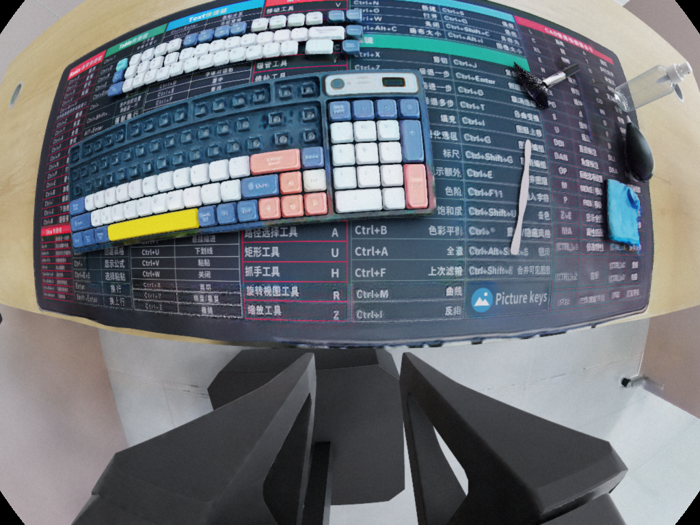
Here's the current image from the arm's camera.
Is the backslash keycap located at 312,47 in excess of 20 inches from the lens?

No.

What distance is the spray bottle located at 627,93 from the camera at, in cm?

20.1 centimetres.

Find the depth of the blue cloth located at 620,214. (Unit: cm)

22.9 centimetres.

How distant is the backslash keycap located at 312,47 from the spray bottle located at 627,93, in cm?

40.0 centimetres.

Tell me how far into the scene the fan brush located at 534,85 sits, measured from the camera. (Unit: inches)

8.8 inches.

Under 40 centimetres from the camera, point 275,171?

Yes.

